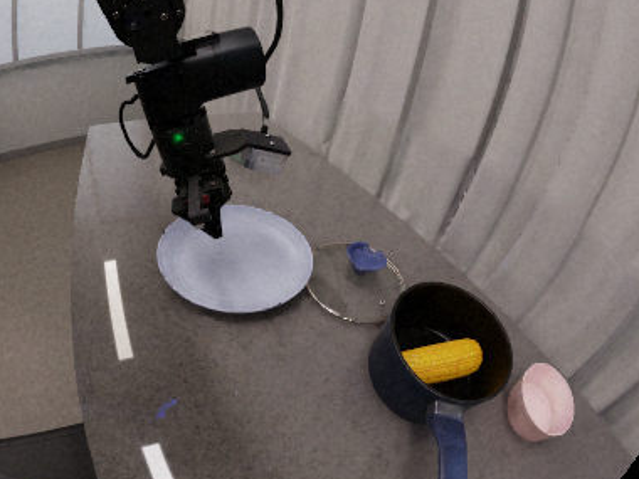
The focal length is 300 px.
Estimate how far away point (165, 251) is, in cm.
41.1
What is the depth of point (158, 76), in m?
0.215
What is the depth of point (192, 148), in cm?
26.1
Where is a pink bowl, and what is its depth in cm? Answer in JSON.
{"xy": [530, 400], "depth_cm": 25.9}
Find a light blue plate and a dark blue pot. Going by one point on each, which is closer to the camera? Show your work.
Light blue plate: at (212, 269), depth ≈ 41.1 cm
Dark blue pot: at (396, 382), depth ≈ 25.6 cm
Depths: 25.6 < 41.1
Closer: dark blue pot
